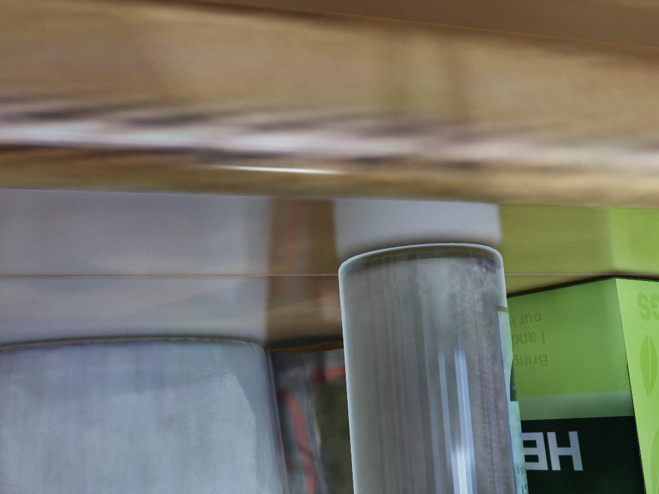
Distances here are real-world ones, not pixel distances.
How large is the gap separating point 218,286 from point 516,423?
0.317ft

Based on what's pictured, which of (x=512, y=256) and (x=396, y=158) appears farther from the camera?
(x=512, y=256)

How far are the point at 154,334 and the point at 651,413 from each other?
20.7 centimetres

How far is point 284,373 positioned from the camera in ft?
1.385

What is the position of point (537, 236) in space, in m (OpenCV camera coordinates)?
(0.051, -0.003, 0.204)

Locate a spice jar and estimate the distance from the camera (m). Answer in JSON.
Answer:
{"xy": [427, 295], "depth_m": 0.196}

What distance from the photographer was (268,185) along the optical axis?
148 millimetres

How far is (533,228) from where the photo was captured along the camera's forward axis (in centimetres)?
19.5

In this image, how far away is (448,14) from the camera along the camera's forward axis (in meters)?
0.200

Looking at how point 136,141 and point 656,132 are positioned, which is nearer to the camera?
point 136,141

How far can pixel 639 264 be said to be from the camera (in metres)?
0.258

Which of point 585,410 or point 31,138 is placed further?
point 585,410

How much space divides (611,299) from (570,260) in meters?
0.039

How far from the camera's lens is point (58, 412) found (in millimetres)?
350

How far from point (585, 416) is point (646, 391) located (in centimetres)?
2.1

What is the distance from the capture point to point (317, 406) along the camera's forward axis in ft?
1.321

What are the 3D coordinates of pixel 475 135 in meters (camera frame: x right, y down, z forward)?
(0.028, -0.022, 0.161)

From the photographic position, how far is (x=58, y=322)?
0.305 m
